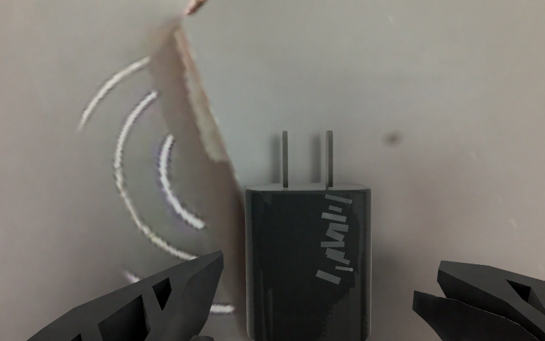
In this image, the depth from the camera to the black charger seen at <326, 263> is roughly 10.3 cm.
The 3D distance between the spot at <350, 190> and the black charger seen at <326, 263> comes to 2.1 cm.
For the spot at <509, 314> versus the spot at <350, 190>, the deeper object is the spot at <350, 190>.
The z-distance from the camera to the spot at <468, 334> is 7.5 cm.
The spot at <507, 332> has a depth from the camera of 6.5 cm.
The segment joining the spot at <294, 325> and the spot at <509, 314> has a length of 5.4 cm.
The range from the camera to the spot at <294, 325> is 10.5 cm.
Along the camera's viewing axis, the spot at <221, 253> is 9.6 cm out.
